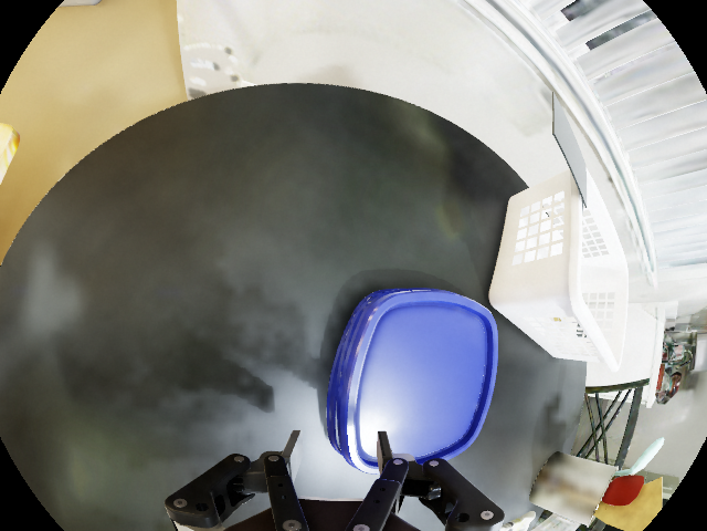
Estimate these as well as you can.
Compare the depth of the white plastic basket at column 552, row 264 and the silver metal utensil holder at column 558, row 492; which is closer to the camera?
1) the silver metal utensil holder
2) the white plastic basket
2
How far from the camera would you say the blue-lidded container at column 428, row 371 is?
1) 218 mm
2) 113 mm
1
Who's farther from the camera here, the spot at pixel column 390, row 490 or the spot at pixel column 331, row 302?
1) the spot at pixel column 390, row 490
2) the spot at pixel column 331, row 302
2
